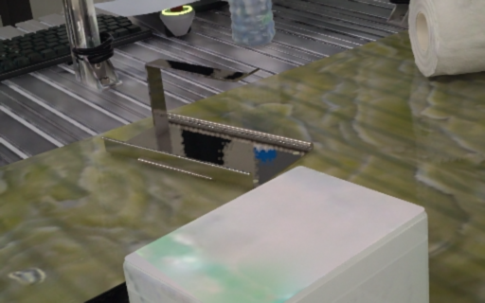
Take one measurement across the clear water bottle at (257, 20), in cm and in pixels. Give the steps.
Real size ≈ 5.7 cm
Opposite edges: (231, 24), (273, 19)
Apparent size = √((273 - 231)² + (24 - 19)²) = 42 px
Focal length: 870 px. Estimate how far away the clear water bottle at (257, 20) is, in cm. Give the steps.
Depth = focal length × real size / apparent size = 870 × 5.7 / 42 = 118.1 cm
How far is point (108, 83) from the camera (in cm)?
107.2
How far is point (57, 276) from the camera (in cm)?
67.6
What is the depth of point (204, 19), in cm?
131.1
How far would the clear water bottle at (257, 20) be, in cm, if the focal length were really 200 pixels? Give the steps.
Depth = focal length × real size / apparent size = 200 × 5.7 / 42 = 27.1 cm
